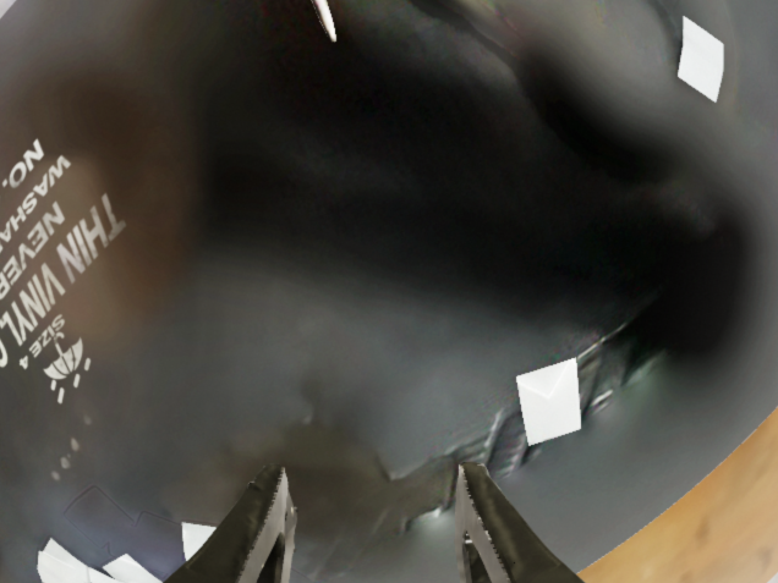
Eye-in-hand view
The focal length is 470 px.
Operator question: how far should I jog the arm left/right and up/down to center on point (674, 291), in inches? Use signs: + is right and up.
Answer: (+4.4, +0.3)
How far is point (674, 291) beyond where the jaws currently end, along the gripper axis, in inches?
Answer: 2.6
